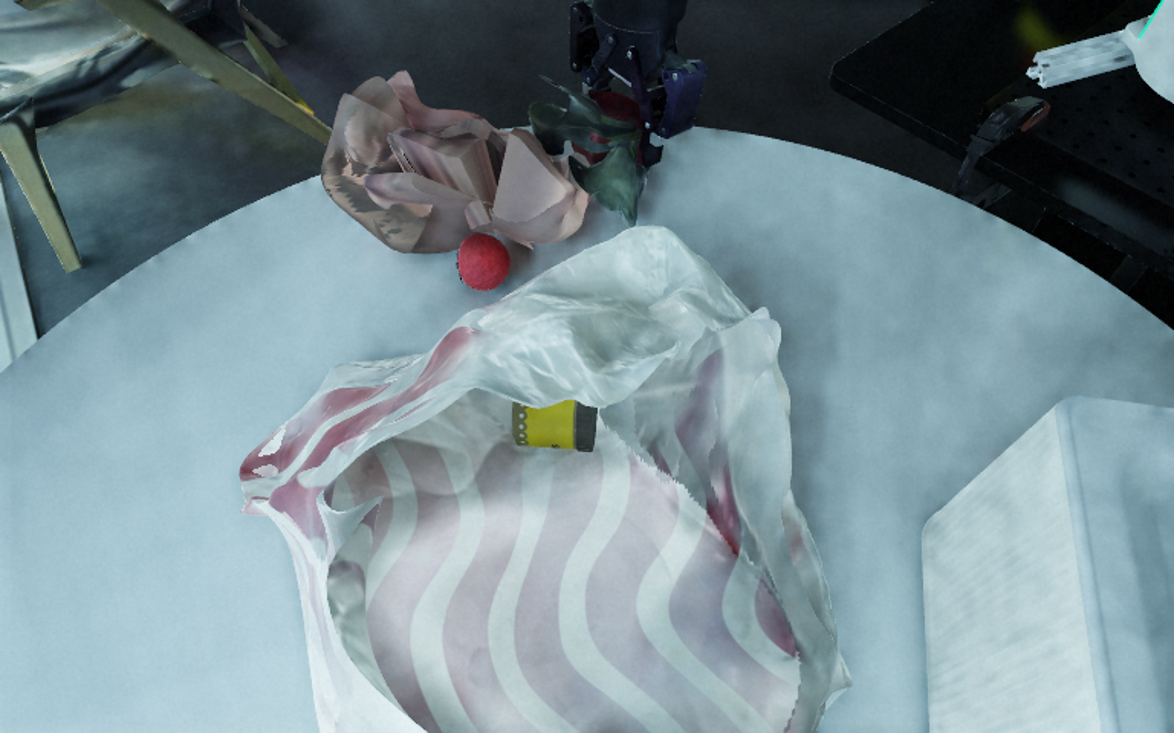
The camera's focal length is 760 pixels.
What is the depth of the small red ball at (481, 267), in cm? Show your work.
Physical span ≈ 4.4 cm
Endpoints: (474, 288), (492, 235)
Apparent span = √((492 - 474)² + (288 - 235)²) = 56 px
Depth = focal length · physical span / apparent span = 760 · 4.4 / 56 = 59.7 cm
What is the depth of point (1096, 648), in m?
0.28
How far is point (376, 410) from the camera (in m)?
0.43
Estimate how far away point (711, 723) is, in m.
0.42
